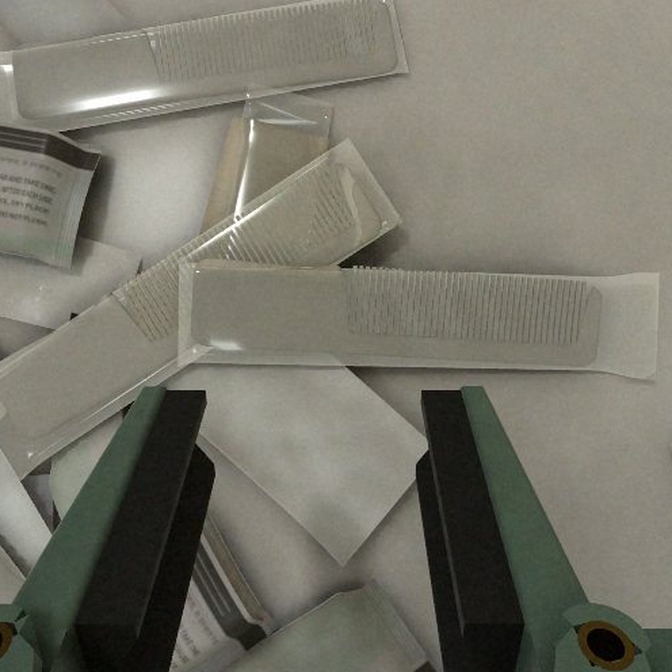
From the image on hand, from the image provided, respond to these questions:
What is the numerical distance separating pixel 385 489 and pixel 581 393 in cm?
7.6

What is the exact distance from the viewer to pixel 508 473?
0.105 meters

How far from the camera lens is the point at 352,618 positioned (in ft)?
0.696

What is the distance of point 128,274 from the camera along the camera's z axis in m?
0.231

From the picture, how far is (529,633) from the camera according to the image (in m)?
0.082

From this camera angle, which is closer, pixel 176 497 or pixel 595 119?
pixel 176 497

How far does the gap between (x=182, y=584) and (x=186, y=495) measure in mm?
17

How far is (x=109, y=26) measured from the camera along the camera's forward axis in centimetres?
23.8

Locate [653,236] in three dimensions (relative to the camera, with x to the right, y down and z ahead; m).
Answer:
(0.114, -0.036, 0.234)

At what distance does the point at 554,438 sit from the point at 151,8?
21.4 centimetres

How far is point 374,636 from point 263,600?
1.52 inches

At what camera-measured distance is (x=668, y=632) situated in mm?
81

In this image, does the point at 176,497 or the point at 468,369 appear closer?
the point at 176,497

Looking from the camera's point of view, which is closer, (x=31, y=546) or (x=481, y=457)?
(x=481, y=457)

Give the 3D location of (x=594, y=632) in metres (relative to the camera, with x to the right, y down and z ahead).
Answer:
(0.029, 0.034, 0.077)

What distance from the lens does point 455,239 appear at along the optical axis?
0.768 ft

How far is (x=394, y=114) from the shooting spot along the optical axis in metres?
0.238
